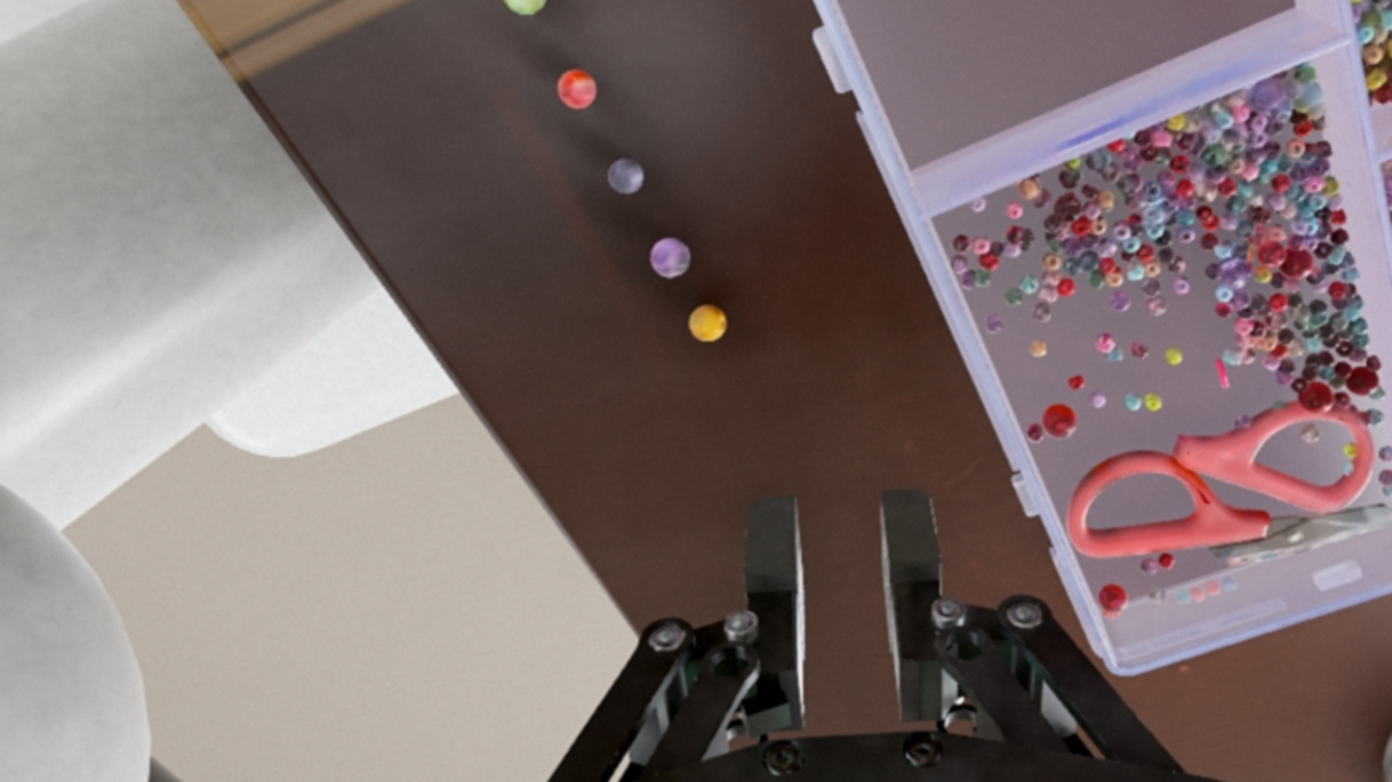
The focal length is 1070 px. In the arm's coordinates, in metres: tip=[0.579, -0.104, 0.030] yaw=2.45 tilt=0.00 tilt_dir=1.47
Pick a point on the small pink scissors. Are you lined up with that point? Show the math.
Small pink scissors: at (1280, 531)
Spot straight below the gripper: (831, 415)
Error right in the picture ≈ 0.089 m
Error up in the picture ≈ -0.032 m
Picture right, in the arm's axes = (cos(yaw), sin(yaw)) = (cos(2.45), sin(2.45)) = (-0.770, 0.638)
Picture up, in the arm's axes = (-sin(yaw), cos(yaw)) = (-0.638, -0.770)
Move = error right · picture right + error up · picture up = 0.089 · (-0.770, 0.638) + (-0.032) · (-0.638, -0.770) = (-0.048, 0.081) m
Target = tip + move = (0.579, -0.104) + (-0.048, 0.081) = (0.531, -0.023) m
Length of the move = √((-0.048)² + 0.081²) = 0.094 m
Lined up (within 0.02 m)? 0.094 ≥ 0.02, so no
